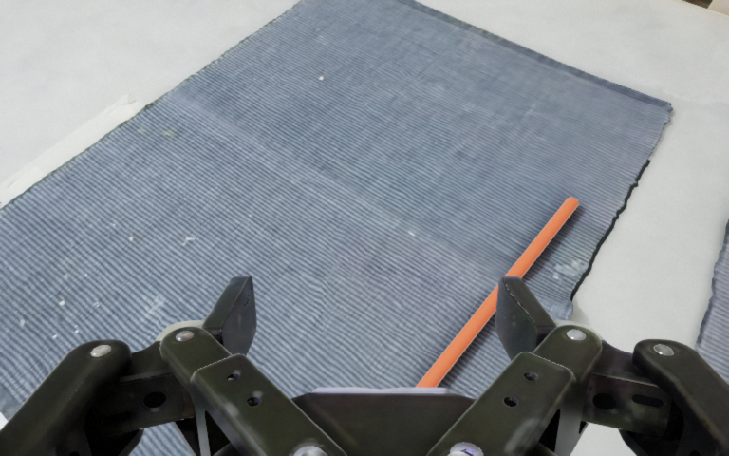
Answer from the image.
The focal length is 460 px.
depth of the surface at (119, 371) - 10.7cm
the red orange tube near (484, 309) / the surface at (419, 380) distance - 5.4cm
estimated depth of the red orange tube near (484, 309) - 25.7cm
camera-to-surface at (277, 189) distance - 31.2cm
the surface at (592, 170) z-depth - 32.2cm
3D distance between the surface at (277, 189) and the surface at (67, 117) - 18.7cm
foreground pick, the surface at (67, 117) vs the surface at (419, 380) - The surface at (419, 380)
